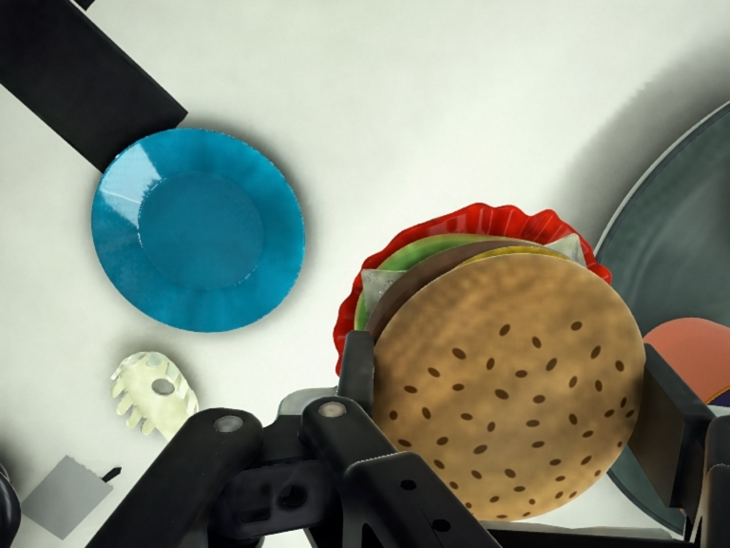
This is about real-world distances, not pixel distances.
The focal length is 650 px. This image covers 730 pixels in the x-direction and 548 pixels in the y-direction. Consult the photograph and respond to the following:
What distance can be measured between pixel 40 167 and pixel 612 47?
0.859 feet

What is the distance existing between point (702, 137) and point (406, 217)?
0.433ft

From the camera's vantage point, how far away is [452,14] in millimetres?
276

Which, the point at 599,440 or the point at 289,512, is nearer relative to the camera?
the point at 289,512

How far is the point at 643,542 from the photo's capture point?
0.306 ft

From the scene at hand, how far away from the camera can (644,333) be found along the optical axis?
1.044 ft

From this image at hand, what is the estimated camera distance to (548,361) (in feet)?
0.442

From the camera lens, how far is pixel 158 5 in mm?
276

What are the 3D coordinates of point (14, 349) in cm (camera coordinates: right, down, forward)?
(-18.0, 3.9, 33.5)

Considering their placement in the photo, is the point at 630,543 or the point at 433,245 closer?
the point at 630,543

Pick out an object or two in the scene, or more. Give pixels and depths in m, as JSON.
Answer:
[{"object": "blue plate", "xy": [189, 233], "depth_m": 0.309}, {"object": "pasta server", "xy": [144, 403], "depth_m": 0.337}]

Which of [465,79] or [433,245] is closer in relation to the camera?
[433,245]

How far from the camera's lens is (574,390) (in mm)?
137

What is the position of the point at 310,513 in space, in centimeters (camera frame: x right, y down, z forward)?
(-1.0, 4.3, 11.8)

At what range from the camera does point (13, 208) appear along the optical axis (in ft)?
1.013

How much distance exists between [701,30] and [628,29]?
3.1 cm

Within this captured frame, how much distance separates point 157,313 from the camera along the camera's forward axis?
0.317m

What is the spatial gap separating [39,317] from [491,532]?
11.69 inches
